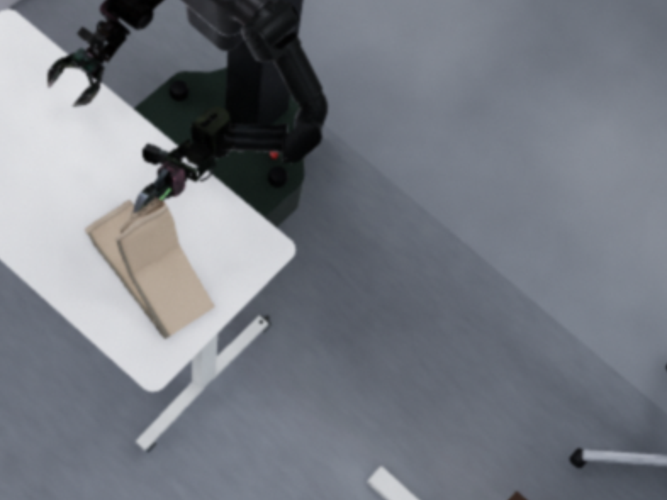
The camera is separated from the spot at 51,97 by 11.6 feet.
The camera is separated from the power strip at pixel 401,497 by 12.9 feet.
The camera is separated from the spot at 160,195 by 10.3 feet.
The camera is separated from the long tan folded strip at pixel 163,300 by 10.6 feet.
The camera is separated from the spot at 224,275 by 11.0 feet.
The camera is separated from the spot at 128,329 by 10.7 feet.
